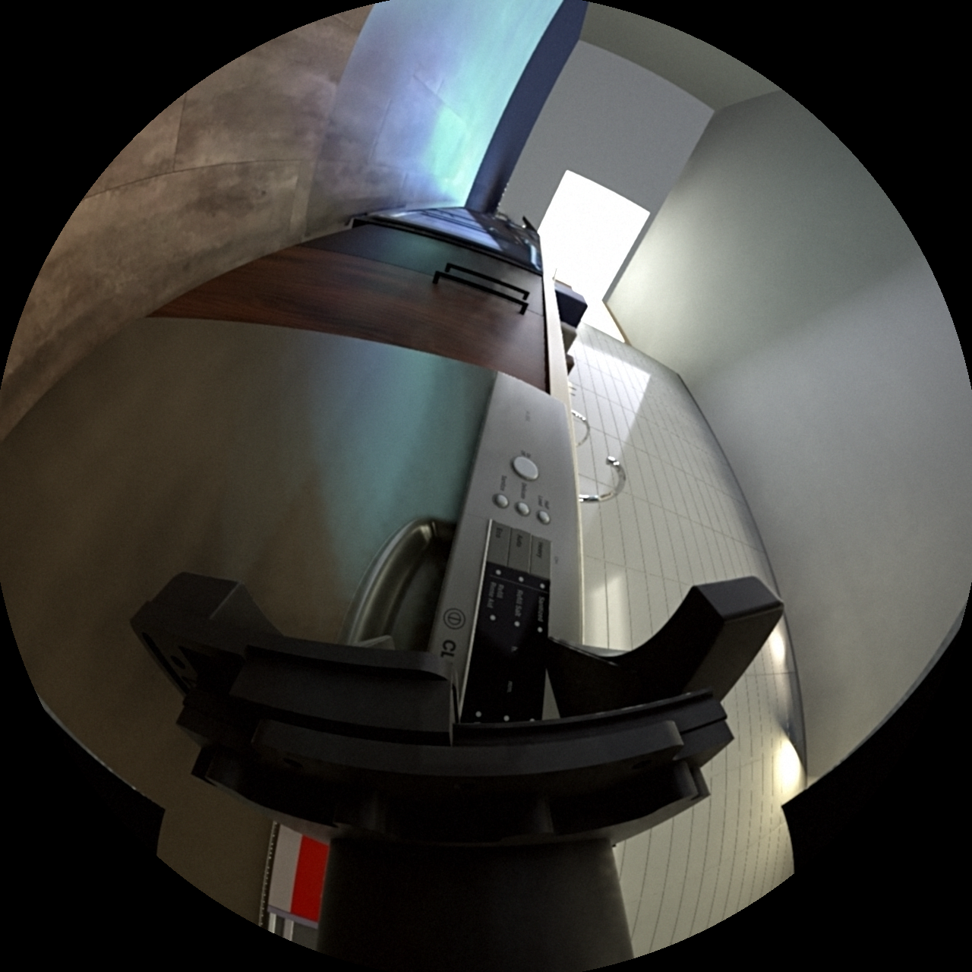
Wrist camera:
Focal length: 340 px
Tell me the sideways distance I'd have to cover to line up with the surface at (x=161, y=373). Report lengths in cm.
Should be 34.1 centimetres to the left.
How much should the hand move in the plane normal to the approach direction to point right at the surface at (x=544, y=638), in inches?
To line the gripper up with the surface at (x=544, y=638) in its own frame, it should move 1.6 inches to the right and 0.7 inches down.
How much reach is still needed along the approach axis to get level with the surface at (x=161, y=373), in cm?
Approx. 17.3 centimetres.
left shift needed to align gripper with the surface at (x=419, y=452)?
yes
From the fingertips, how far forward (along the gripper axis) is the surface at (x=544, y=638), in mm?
Something like 18 millimetres.
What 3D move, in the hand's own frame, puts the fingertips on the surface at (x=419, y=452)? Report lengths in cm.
Go 3.7 centimetres to the left, 5.2 centimetres up and 13.3 centimetres forward.
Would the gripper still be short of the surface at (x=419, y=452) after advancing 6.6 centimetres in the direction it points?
yes
